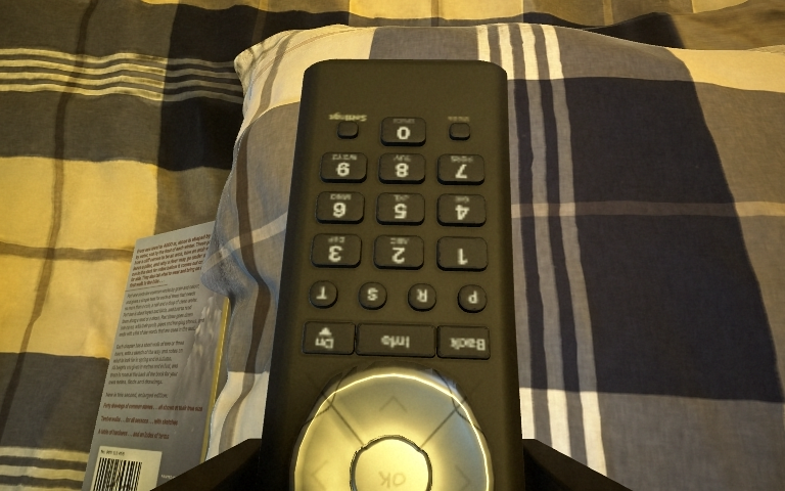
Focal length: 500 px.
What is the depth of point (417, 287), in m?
0.096
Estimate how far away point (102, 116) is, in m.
0.387
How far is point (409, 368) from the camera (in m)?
0.090
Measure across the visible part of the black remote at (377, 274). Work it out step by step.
Actual size ≈ 4.7 cm
Endpoints: (281, 274), (514, 274)
Apparent size = 514 - 281 = 233 px
